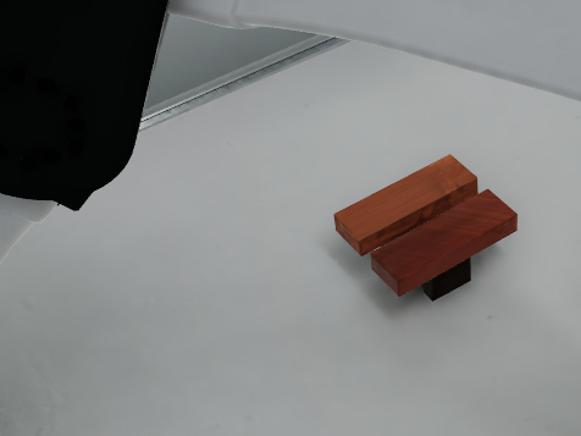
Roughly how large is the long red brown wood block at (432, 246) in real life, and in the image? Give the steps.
Actual size ~ 9.1 cm
Edges: (379, 277), (507, 205)
Size in the image = sqrt((507 - 379)**2 + (277 - 205)**2) = 147 px
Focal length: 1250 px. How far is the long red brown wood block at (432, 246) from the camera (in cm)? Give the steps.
Depth = focal length * actual size / size in the image = 1250 * 9.1 / 147 = 77.4 cm
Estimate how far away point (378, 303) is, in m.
0.77
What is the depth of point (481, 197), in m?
0.76
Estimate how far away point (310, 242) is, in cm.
80.5
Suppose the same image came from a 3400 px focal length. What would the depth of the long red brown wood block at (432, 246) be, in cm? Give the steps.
Depth = focal length * actual size / size in the image = 3400 * 9.1 / 147 = 210.5 cm
